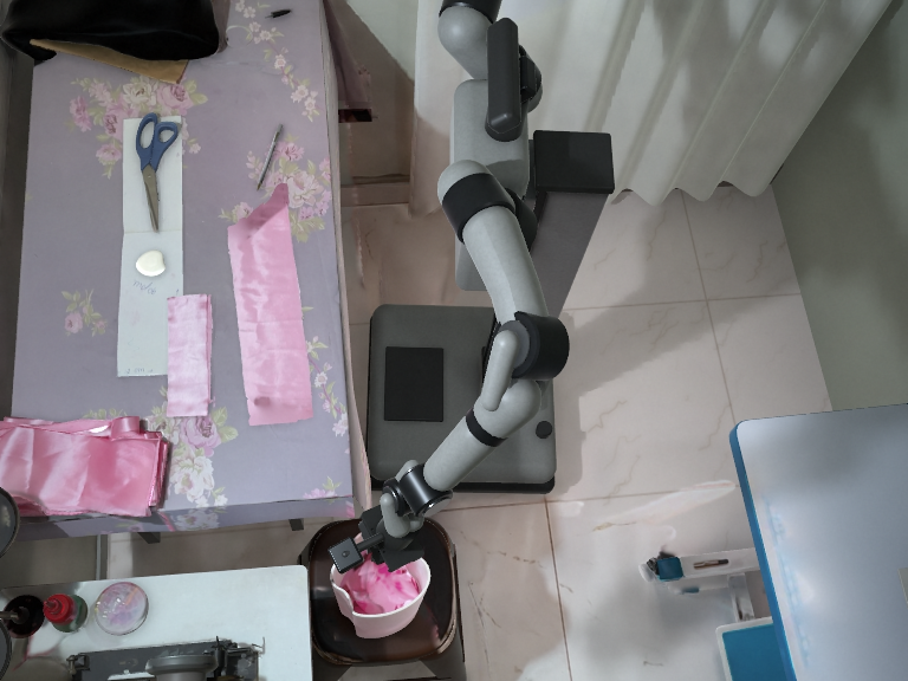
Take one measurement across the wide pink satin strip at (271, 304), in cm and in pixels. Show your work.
Actual size ≈ 11.1 cm
Endpoints: (236, 309), (300, 301)
Size in the image = √((300 − 236)² + (309 − 301)²) = 64 px
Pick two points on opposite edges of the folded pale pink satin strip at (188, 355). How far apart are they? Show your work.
Actual size ≈ 7.1 cm
Endpoints: (167, 355), (210, 355)
Size in the image = 210 − 167 = 43 px
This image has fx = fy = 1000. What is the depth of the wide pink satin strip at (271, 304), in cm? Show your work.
Distance = focal length × actual size / size in the image = 1000 × 11.1 / 64 = 173.4 cm
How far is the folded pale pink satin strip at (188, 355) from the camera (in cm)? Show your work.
Distance = focal length × actual size / size in the image = 1000 × 7.1 / 43 = 165.1 cm
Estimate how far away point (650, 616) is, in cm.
253.7
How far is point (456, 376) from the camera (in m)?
2.548
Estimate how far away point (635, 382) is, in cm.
279.4
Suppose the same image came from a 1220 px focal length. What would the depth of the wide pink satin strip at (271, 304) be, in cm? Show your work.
Distance = focal length × actual size / size in the image = 1220 × 11.1 / 64 = 211.6 cm
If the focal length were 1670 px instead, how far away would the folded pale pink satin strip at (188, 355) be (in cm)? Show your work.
Distance = focal length × actual size / size in the image = 1670 × 7.1 / 43 = 275.7 cm
